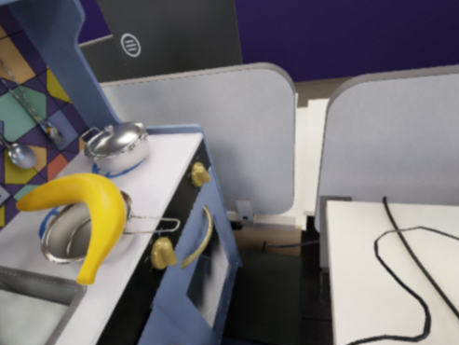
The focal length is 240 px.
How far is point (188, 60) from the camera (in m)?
0.624
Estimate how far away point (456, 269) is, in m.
0.328
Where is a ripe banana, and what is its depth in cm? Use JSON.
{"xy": [100, 200], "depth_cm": 23.2}
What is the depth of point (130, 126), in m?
0.389
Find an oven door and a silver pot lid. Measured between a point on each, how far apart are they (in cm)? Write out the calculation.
Oven door: at (199, 251), depth ≈ 37.0 cm
Silver pot lid: at (116, 144), depth ≈ 35.5 cm
Difference across the image ≈ 20.0 cm
Depth difference = 37.0 - 35.5 = 1.5 cm
Straight-line distance = √(difference across the image² + depth difference²) = √(20.0² + 1.5²) = 20.1 cm
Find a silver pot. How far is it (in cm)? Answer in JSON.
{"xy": [119, 160], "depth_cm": 35.6}
